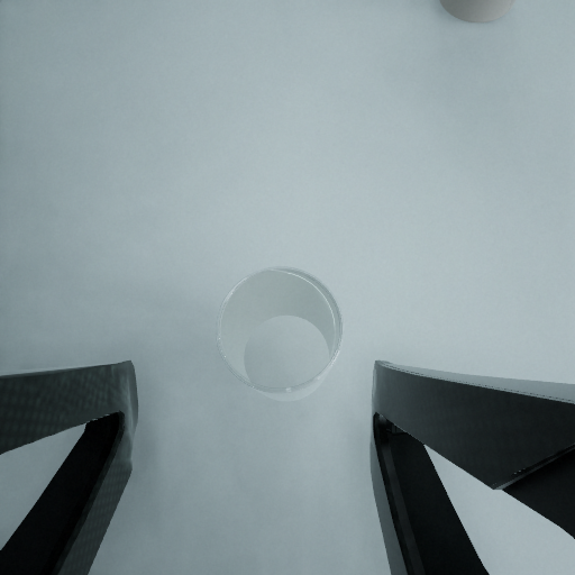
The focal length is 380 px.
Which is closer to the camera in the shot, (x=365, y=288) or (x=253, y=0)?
(x=365, y=288)

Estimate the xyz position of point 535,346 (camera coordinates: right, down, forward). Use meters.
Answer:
(0.069, 0.016, 0.106)

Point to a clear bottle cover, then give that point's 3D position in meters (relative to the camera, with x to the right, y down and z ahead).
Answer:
(286,321), at (0.000, 0.006, 0.068)

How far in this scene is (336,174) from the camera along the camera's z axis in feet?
0.409

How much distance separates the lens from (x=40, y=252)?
11.9 cm

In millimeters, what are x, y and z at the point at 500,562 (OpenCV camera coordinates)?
(51, 65, 91)

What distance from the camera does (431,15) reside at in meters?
0.145

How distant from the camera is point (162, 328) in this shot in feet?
0.362

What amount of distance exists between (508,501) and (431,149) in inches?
4.09

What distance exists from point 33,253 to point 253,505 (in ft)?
0.325

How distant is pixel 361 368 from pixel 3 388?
82 millimetres

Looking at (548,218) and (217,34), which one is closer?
(548,218)

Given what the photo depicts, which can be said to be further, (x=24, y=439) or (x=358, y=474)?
(x=358, y=474)

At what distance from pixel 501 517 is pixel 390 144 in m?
0.111

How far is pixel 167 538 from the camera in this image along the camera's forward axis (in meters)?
0.094

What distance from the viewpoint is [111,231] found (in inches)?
4.74

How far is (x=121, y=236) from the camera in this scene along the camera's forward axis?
12.0 centimetres

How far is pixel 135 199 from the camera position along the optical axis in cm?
12.4
